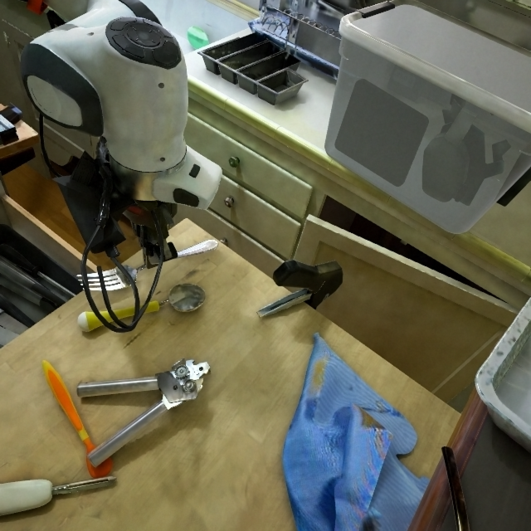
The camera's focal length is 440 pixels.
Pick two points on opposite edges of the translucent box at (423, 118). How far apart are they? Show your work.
Actual size ~ 38.8 cm
Opposite edges: (390, 195), (466, 22)
Size in pixels = sqrt((466 - 390)**2 + (195 - 22)**2) = 189 px
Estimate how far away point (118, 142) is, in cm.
47.5
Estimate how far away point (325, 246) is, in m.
1.078
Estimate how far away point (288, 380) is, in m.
0.639
